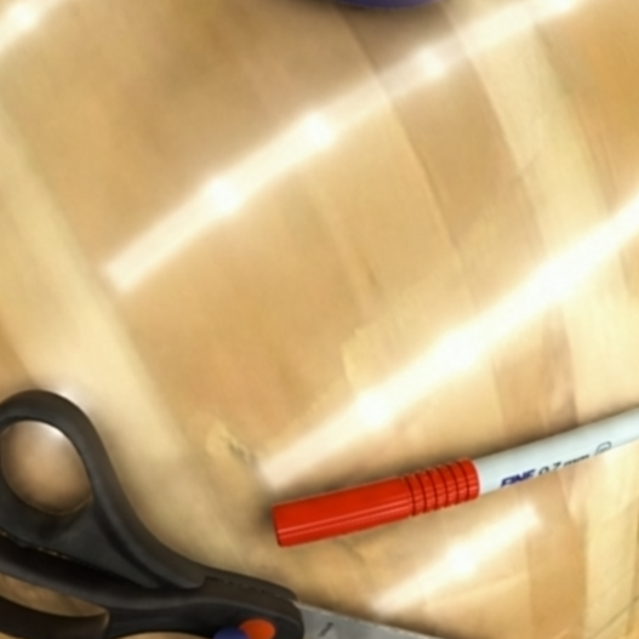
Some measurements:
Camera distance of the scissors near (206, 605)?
105 mm
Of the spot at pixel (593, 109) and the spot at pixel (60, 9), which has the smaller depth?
The spot at pixel (60, 9)
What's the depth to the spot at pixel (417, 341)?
118 mm
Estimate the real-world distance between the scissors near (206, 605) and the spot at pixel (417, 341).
85 mm
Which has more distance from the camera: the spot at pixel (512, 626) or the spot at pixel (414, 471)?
The spot at pixel (512, 626)
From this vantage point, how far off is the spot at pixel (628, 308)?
129 mm
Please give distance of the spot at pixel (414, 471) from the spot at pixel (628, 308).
82 mm
